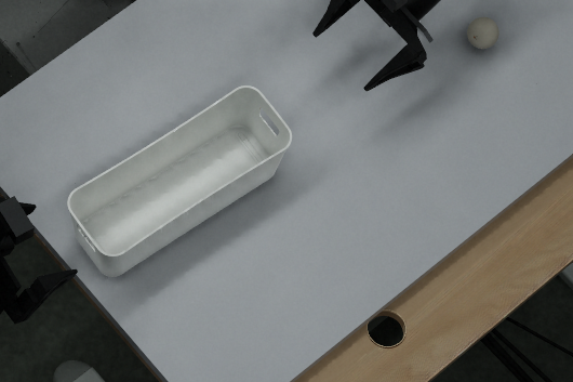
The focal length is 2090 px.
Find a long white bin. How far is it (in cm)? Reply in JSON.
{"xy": [172, 192], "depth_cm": 252.8}
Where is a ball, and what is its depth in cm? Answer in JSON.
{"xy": [481, 30], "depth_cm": 261.0}
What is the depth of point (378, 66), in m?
2.621
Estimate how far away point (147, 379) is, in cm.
308.0
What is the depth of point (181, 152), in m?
2.526
